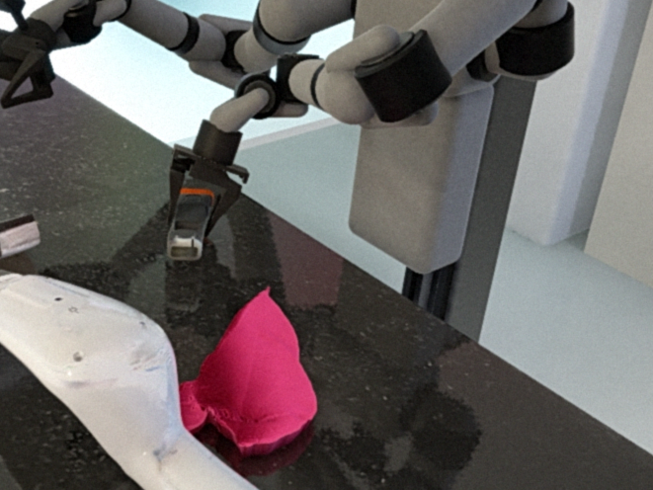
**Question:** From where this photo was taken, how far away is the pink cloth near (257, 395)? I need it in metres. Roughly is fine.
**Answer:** 1.10 m

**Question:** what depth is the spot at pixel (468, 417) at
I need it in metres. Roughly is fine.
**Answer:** 1.14 m

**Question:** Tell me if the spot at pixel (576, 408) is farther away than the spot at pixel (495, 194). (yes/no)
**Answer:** No

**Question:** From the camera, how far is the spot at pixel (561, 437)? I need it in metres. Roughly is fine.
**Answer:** 1.13 m

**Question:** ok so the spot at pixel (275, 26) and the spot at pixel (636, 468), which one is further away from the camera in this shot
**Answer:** The spot at pixel (275, 26)

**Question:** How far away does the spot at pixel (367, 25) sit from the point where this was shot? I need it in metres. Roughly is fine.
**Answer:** 1.39 m

